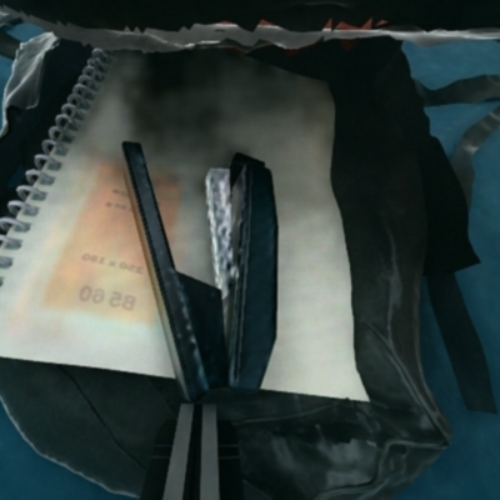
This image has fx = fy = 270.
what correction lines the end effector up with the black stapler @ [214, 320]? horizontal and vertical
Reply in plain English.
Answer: To line the gripper up with the black stapler, it should move 0.006 metres to the right and 0.041 metres up.
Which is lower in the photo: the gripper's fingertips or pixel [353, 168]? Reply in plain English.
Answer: The gripper's fingertips are lower in the photo.
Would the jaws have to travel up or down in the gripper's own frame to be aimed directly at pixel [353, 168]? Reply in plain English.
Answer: To aim directly at pixel [353, 168], the end effector must shift, in its own frame, up.
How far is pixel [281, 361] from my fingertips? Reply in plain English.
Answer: The distance separating pixel [281, 361] from the fingertips is 0.051 metres.
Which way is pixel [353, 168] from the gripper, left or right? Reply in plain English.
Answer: Pixel [353, 168] is positioned to the gripper's right.
